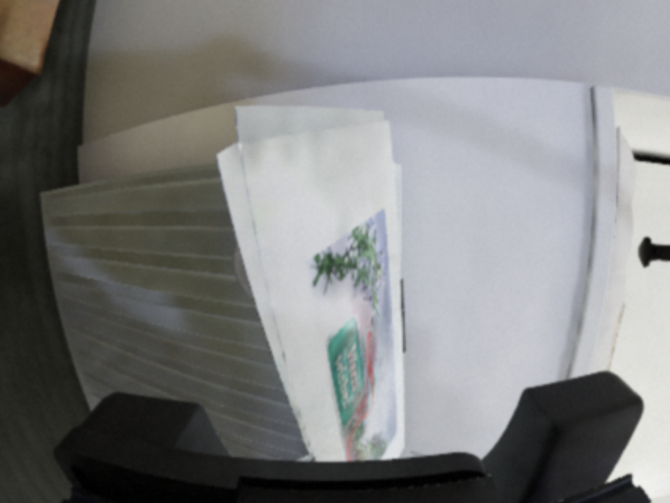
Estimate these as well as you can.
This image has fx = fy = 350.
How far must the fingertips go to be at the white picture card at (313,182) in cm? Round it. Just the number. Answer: 13
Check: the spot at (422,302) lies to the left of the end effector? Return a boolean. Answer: false
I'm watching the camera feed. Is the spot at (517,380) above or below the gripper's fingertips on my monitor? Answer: above
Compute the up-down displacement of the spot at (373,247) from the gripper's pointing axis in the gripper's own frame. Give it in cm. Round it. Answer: up 8
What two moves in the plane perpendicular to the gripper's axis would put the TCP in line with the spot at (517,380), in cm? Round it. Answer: right 17, then down 8
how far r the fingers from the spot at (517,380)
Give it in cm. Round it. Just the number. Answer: 24
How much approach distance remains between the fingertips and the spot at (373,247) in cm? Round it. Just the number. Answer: 9
